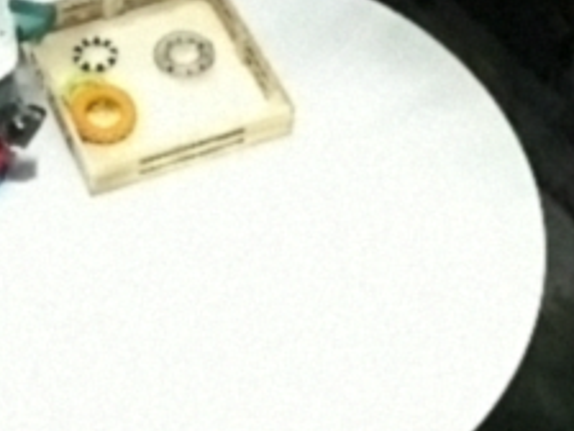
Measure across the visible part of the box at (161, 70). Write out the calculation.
Actual size ≈ 28.9 cm
Edges: (48, 106), (255, 41)
Size in pixels = √((255 − 48)² + (106 − 41)²) = 217 px
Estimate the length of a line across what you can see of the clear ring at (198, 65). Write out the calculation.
Actual size ≈ 8.2 cm
Edges: (154, 55), (215, 55)
Size in pixels = 215 − 154 = 61 px
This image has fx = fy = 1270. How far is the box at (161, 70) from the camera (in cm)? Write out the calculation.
Depth = focal length × actual size / size in pixels = 1270 × 28.9 / 217 = 169.1 cm
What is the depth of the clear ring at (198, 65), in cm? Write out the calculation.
Depth = focal length × actual size / size in pixels = 1270 × 8.2 / 61 = 170.7 cm
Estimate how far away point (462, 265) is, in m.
1.544
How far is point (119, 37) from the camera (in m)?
1.763
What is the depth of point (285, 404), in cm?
143.7
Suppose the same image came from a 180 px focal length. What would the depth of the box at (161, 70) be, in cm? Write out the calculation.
Depth = focal length × actual size / size in pixels = 180 × 28.9 / 217 = 24.0 cm
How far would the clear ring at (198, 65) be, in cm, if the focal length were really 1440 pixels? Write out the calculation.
Depth = focal length × actual size / size in pixels = 1440 × 8.2 / 61 = 193.6 cm
